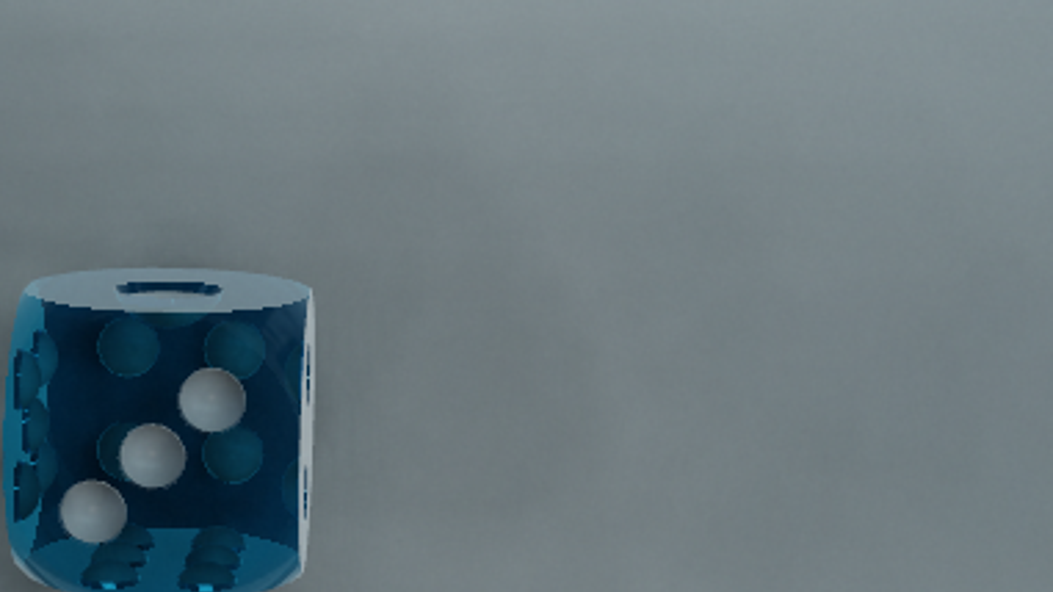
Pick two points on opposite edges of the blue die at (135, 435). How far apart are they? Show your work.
True span ~ 1.2 cm
Endpoints: (3, 435), (312, 435)
Span in the image = 312 - 3 = 309 px
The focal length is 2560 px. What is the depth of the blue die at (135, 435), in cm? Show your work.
Distance = focal length * true span / span in the image = 2560 * 1.2 / 309 = 9.9 cm
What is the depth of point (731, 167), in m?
0.113
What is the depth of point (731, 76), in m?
0.113
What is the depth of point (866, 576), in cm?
11.6
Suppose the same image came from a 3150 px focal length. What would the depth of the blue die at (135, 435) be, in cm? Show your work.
Distance = focal length * true span / span in the image = 3150 * 1.2 / 309 = 12.2 cm
